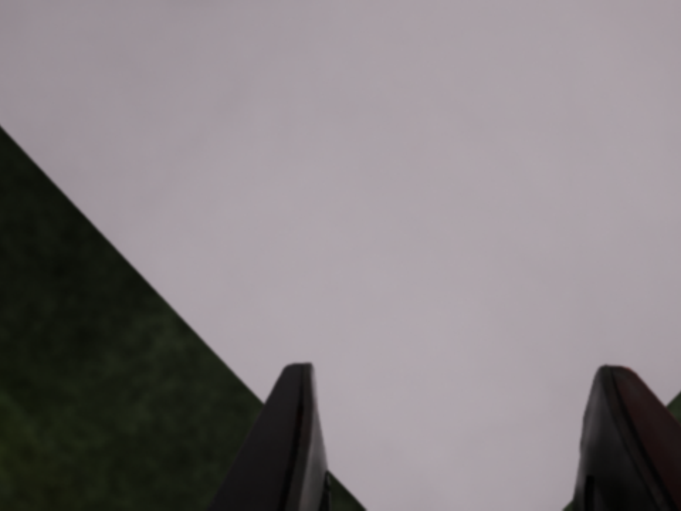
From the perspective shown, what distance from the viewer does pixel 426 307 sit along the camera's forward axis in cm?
35.5

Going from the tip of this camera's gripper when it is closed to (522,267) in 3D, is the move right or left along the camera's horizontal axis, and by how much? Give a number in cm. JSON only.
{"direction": "right", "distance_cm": 6.4}

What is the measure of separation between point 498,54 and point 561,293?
10.3 cm

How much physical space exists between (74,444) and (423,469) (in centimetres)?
64.1

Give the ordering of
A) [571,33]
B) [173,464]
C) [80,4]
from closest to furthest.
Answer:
[80,4], [571,33], [173,464]

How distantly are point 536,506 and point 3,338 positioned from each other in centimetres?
68.5

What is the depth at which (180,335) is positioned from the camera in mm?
916

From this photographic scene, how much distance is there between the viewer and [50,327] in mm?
902

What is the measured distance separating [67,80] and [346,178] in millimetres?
114

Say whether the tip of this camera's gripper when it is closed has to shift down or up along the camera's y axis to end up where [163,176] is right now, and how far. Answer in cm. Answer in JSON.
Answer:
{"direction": "up", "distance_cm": 4.9}

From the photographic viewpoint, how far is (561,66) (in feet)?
1.173

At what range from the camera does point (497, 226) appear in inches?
14.07

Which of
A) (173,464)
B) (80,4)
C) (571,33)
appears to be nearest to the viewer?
(80,4)

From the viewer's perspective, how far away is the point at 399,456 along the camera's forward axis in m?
0.357

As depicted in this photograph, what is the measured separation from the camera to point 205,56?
0.341 m

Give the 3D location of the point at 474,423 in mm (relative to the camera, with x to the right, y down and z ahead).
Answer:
(56, 71, 360)

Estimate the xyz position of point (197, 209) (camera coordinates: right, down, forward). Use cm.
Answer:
(-5.6, -1.8, 34.3)

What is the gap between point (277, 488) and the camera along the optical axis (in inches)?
3.06

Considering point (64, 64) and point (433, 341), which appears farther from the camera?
point (433, 341)

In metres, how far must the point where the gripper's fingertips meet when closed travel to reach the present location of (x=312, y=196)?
0.251

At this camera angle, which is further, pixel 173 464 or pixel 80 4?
pixel 173 464

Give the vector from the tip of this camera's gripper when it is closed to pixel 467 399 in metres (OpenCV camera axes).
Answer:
(0.041, 0.042, 0.257)

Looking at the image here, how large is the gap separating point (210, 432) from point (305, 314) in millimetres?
609

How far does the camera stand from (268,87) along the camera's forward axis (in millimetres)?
344

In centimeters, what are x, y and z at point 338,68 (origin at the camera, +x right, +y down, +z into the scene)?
(-0.1, -7.5, 34.7)

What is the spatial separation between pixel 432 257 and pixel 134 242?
12.0 cm

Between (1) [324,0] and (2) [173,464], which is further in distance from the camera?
(2) [173,464]
